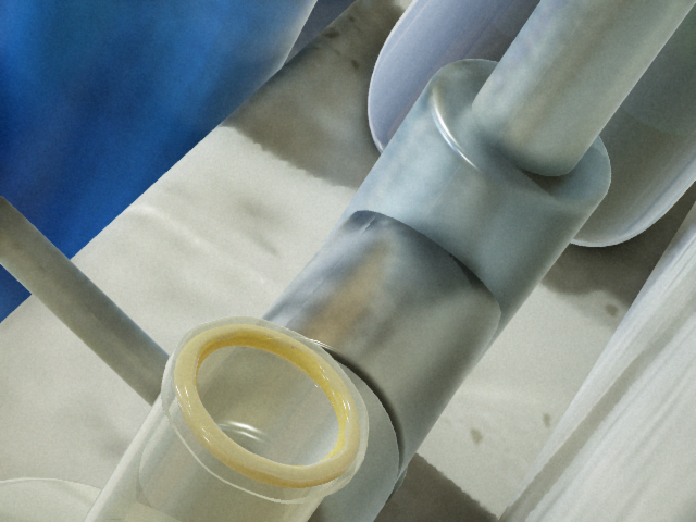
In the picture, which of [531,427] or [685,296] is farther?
[531,427]

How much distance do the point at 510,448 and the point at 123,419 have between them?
107mm

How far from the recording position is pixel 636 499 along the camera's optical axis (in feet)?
1.004

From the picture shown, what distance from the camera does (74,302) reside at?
37.9cm

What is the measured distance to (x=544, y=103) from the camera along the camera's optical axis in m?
0.416

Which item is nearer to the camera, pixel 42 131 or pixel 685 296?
pixel 685 296

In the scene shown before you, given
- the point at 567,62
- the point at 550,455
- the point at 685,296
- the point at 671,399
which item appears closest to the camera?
the point at 671,399

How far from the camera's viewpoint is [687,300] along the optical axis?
44.7 centimetres

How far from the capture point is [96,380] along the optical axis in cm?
48.1

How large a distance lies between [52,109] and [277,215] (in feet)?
0.283

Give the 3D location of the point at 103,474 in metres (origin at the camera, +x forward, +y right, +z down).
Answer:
(0.462, -0.053, 0.047)

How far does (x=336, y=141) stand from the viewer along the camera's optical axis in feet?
1.924

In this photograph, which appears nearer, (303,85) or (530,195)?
(530,195)

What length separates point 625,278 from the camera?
0.605 meters

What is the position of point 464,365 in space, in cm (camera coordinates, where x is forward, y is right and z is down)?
(42.8, 2.4, 2.1)

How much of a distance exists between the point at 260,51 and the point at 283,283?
9.1 centimetres

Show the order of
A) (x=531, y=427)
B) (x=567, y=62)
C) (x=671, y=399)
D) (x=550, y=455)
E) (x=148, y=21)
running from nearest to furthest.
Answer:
(x=671, y=399), (x=567, y=62), (x=550, y=455), (x=531, y=427), (x=148, y=21)

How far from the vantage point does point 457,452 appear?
1.707 feet

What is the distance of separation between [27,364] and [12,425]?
0.76 inches

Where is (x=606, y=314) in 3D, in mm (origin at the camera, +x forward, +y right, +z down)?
(589, 72, 15)

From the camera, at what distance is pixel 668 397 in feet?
1.174

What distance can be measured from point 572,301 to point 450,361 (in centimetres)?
17.2

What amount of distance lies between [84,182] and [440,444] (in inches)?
6.03
